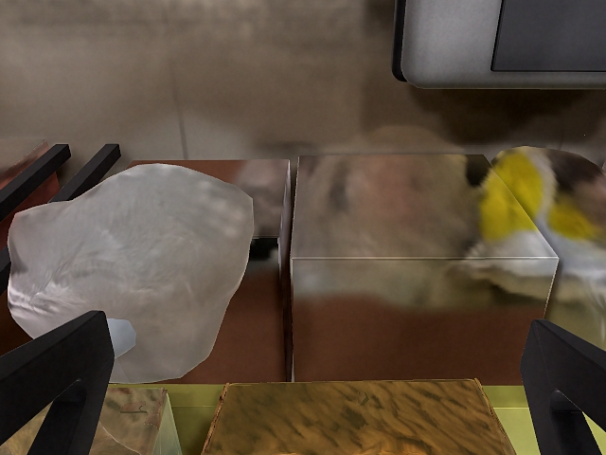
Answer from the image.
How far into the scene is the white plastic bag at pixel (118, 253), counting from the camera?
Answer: 61.7 centimeters or so.
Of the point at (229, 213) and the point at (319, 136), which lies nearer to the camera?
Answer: That would be the point at (229, 213).
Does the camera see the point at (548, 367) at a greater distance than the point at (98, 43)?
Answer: no
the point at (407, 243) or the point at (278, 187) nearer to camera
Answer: the point at (407, 243)
